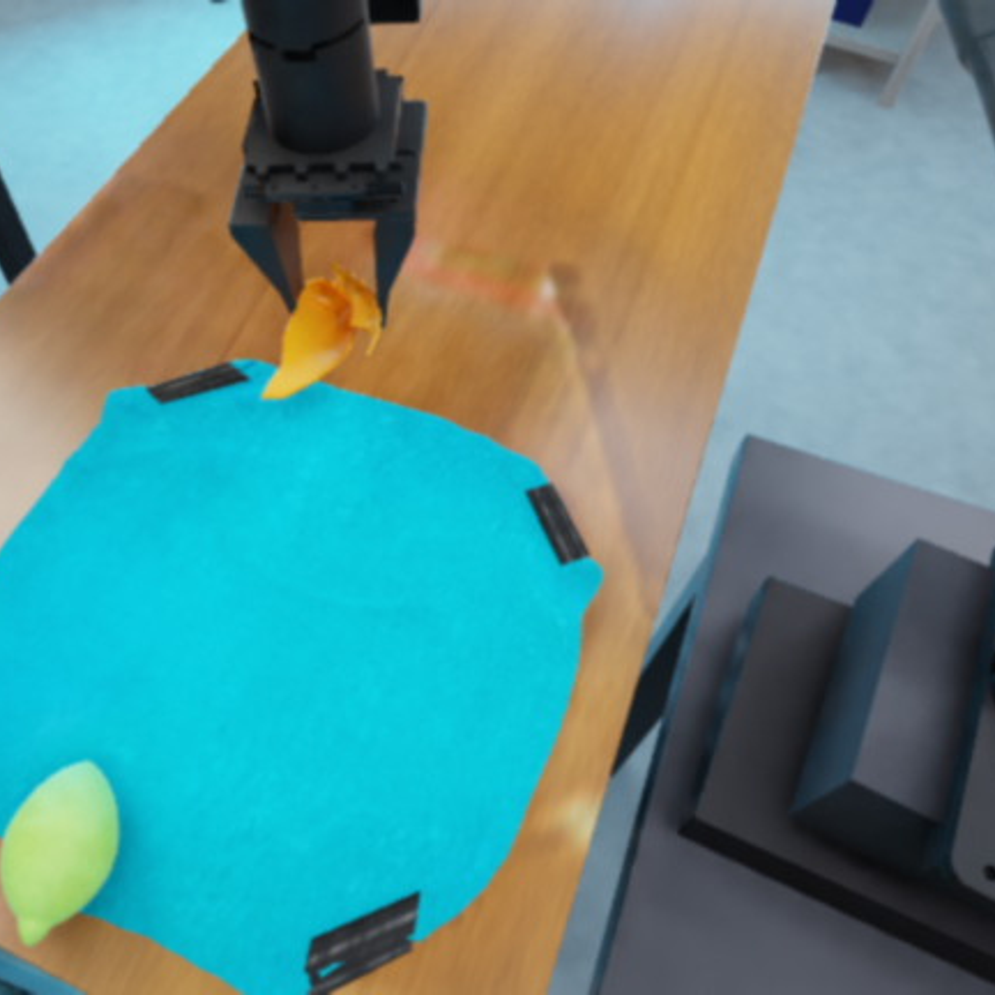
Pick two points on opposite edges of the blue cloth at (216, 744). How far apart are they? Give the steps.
Actual span ≈ 31.3 cm
Edge pixels: (125, 930), (385, 401)
Apparent span = √((385 − 125)² + (930 − 401)²) = 589 px
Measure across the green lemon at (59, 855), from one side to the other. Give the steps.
Actual span ≈ 4.8 cm
Edge pixels: (16, 812), (96, 892)
Apparent span = √((96 − 16)² + (892 − 812)²) = 113 px
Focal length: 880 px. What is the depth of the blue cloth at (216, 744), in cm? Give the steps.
Distance = focal length × actual span ÷ apparent span = 880 × 31.3 ÷ 589 = 46.8 cm
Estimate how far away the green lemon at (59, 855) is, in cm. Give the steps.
Distance = focal length × actual span ÷ apparent span = 880 × 4.8 ÷ 113 = 37.4 cm
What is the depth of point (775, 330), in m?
1.58
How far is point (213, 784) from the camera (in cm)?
42.0
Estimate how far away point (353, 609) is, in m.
0.47
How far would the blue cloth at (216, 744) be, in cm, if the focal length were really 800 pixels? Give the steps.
Distance = focal length × actual span ÷ apparent span = 800 × 31.3 ÷ 589 = 42.5 cm
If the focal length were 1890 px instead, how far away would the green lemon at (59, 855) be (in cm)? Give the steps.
Distance = focal length × actual span ÷ apparent span = 1890 × 4.8 ÷ 113 = 80.3 cm
